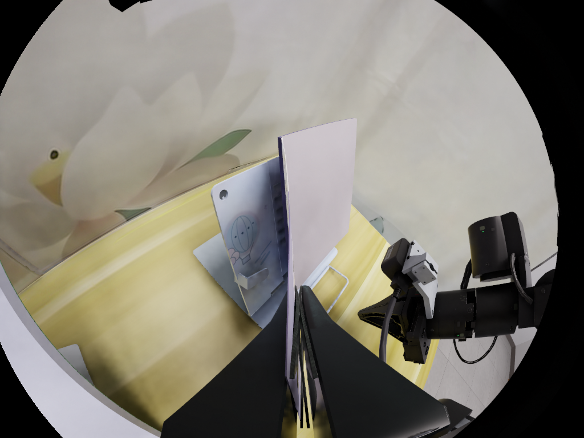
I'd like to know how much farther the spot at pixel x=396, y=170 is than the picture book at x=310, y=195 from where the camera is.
19.7 cm.
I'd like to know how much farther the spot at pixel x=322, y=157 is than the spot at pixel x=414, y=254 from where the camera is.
7.1 cm.
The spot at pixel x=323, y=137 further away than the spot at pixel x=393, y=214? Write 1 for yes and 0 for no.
0
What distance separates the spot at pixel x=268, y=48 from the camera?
21.8 cm.
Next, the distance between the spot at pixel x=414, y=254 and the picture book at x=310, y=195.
14.0 cm.
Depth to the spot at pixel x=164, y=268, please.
26.4 cm.
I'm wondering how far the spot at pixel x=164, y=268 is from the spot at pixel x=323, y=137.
27.3 cm.
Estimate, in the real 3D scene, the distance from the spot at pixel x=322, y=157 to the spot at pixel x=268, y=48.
16.2 cm.
